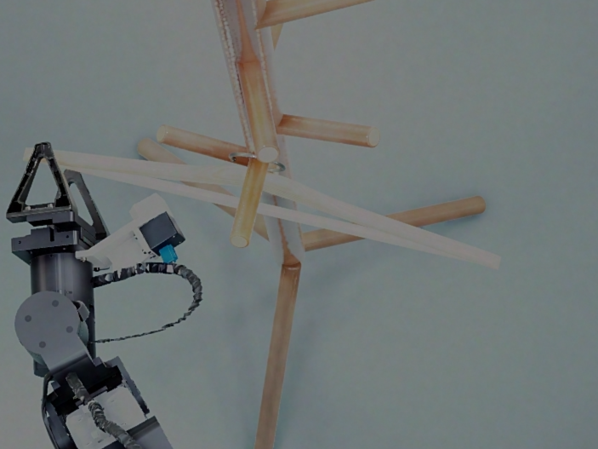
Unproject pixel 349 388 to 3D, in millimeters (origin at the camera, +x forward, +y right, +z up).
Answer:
(3218, 58, -191)

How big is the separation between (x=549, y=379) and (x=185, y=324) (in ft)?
1.413

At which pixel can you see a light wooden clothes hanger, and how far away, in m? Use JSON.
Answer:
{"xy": [377, 225], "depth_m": 2.460}

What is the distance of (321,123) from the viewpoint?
218.1cm

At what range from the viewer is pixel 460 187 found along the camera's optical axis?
127.94 inches

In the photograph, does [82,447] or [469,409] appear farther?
[469,409]

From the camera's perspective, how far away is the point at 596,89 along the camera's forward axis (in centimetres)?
326.5

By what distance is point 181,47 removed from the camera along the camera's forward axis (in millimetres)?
3274

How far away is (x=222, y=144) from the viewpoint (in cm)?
240.6

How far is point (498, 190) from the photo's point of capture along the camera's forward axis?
3.249 m

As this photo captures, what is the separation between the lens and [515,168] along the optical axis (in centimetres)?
325.2

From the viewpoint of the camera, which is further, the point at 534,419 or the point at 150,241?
the point at 534,419

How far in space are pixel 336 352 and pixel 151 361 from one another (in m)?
0.216

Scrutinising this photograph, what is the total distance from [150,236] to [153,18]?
0.839 meters

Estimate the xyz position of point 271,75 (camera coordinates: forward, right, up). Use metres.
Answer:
(2.008, -0.020, 0.108)

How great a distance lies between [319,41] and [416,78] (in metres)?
0.123

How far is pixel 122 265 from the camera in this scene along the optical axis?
249.3 cm
